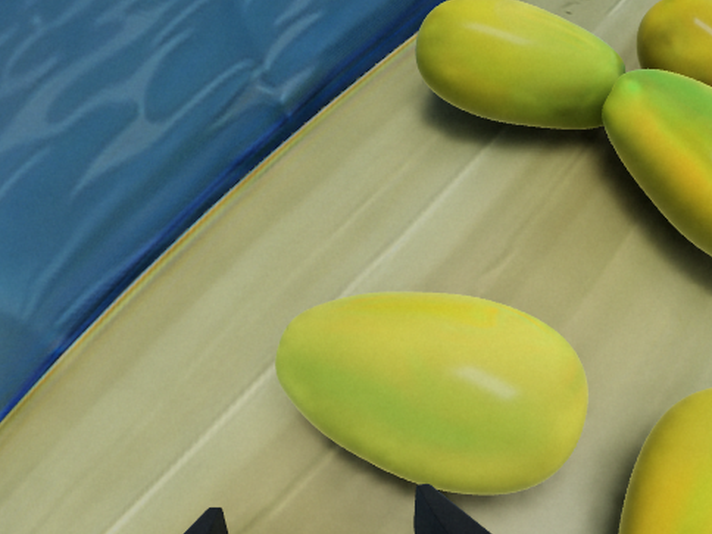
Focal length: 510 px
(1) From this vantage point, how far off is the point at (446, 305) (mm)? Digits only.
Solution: 160
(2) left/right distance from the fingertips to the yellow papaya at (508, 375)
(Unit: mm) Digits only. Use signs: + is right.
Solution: +54
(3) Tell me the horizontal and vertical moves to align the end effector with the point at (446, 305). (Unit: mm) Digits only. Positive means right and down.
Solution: (+42, -26)
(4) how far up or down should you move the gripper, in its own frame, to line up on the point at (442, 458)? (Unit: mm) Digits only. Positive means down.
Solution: +10
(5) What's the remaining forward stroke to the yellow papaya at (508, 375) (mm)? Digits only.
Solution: 34
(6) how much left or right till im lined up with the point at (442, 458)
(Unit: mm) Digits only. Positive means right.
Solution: +37
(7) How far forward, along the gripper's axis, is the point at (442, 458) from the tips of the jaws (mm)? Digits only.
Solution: 32
